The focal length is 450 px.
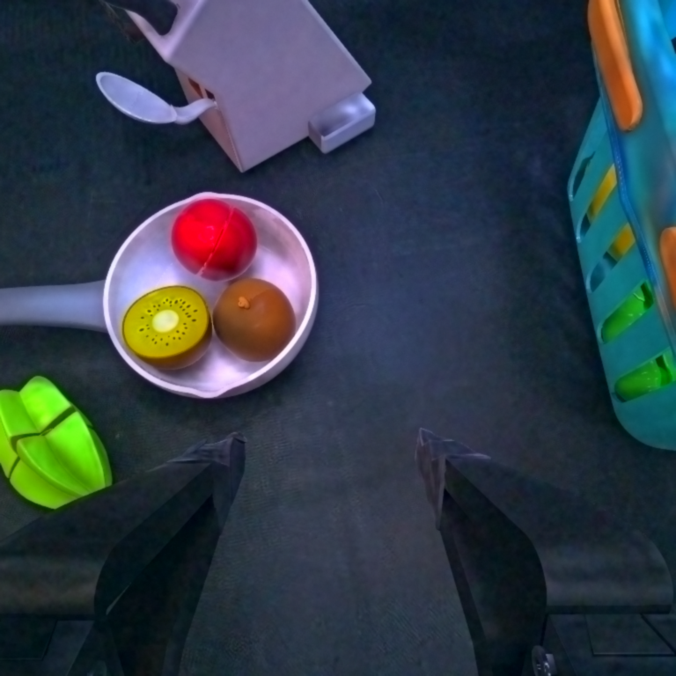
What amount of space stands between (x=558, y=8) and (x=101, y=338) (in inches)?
16.67

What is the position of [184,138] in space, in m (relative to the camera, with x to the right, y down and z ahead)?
(-0.109, -0.141, 0.318)

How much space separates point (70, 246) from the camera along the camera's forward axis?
0.290 meters

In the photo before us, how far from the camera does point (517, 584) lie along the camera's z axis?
0.341 ft

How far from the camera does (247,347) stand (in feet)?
0.793

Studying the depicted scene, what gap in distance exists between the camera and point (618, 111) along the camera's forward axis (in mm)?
183

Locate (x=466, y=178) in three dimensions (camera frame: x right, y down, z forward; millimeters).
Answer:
(88, -109, 308)

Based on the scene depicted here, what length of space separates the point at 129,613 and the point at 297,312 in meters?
0.189

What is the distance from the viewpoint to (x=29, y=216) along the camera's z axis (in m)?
0.297

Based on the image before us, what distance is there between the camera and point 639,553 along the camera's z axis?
70 mm

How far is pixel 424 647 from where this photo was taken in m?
0.220

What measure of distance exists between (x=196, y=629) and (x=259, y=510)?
0.202 ft

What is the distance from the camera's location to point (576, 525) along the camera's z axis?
7.7 cm

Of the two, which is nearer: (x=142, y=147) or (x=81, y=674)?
(x=81, y=674)

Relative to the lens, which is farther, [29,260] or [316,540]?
[29,260]

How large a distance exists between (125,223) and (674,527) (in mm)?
368

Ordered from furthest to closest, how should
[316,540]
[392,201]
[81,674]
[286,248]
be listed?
1. [392,201]
2. [286,248]
3. [316,540]
4. [81,674]

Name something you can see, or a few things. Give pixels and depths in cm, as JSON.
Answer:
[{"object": "toy spoon", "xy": [133, 99], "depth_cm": 22.7}, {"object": "round red fruit", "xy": [222, 261], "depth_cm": 24.0}, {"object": "green toy food", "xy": [77, 450], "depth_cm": 22.1}, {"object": "round brown fruit", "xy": [243, 323], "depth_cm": 23.6}, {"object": "kiwi", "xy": [160, 333], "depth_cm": 23.6}]
